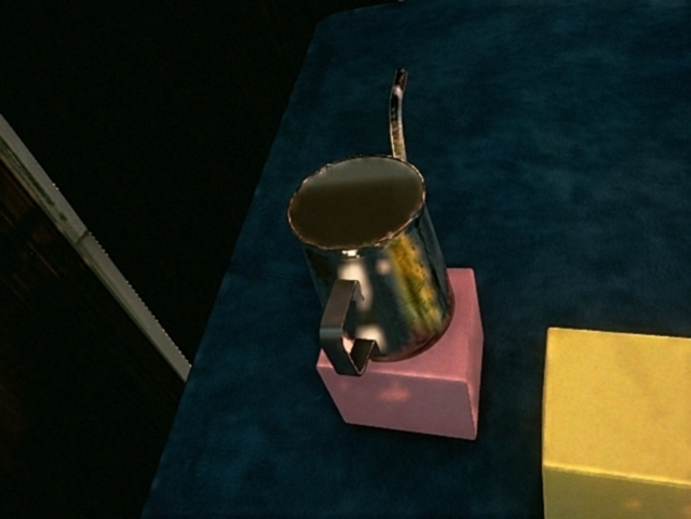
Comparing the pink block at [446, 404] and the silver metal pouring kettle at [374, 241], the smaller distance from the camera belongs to the silver metal pouring kettle.
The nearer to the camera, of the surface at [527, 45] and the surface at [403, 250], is the surface at [403, 250].
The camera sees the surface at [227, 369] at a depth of 40.5 cm.
